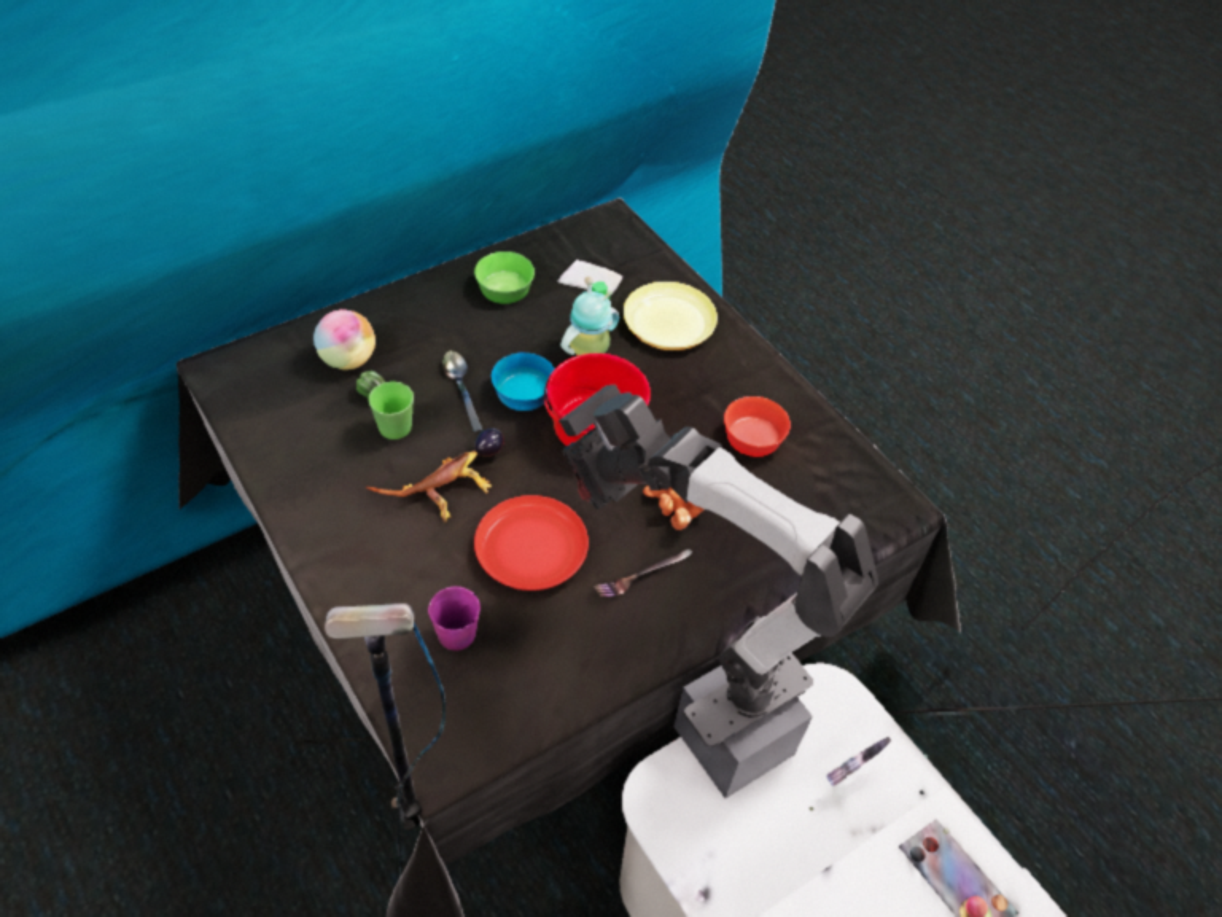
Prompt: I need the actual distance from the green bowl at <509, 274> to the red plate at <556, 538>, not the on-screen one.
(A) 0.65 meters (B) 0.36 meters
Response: (A) 0.65 meters

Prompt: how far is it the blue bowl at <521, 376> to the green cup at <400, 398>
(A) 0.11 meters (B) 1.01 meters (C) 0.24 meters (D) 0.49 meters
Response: (C) 0.24 meters

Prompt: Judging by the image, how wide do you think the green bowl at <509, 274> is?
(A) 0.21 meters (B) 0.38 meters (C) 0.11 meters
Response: (C) 0.11 meters

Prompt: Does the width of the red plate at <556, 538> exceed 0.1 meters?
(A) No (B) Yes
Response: (B) Yes

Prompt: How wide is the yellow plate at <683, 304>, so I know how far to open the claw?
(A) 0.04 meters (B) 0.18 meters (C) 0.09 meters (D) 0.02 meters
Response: (B) 0.18 meters

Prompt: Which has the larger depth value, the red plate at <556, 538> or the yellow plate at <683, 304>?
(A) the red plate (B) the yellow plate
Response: (B) the yellow plate

